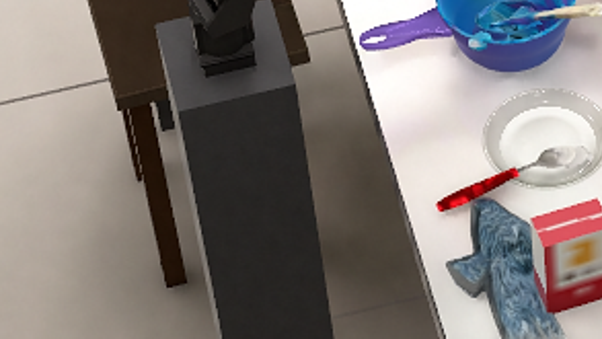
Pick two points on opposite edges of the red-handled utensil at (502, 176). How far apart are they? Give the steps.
Real span ~ 16.9 cm
Opposite edges: (435, 203), (574, 149)
Apparent span = sqrt((574 - 435)**2 + (203 - 149)**2) = 149 px
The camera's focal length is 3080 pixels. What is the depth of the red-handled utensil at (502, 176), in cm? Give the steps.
Depth = focal length * real span / apparent span = 3080 * 16.9 / 149 = 349.3 cm
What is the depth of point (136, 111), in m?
4.045
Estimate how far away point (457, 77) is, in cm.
354.9
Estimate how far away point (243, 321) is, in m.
3.861
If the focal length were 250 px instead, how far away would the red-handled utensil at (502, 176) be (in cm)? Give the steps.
Depth = focal length * real span / apparent span = 250 * 16.9 / 149 = 28.4 cm
